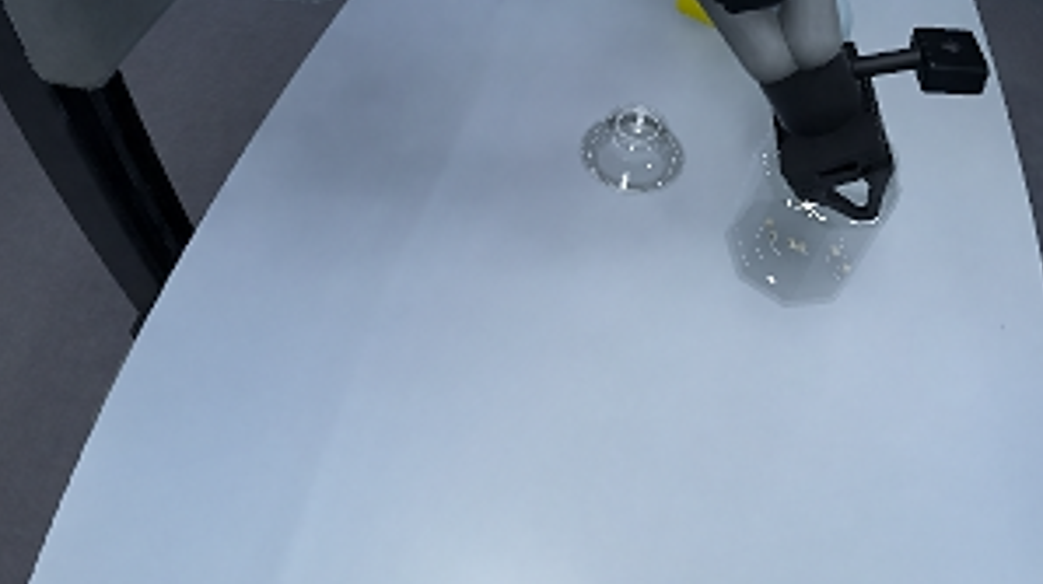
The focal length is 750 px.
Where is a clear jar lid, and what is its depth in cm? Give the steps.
Pixel: (614, 155)
Edges: (595, 180), (671, 126)
Span in pixels = sqrt((671 - 595)^2 + (180 - 126)^2) = 93 px
True span ≈ 8.2 cm
Distance from the camera = focal length * true span / span in pixels = 750 * 8.2 / 93 = 66.1 cm
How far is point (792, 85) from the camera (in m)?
0.416
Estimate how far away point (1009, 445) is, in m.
0.560
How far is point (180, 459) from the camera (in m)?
0.482
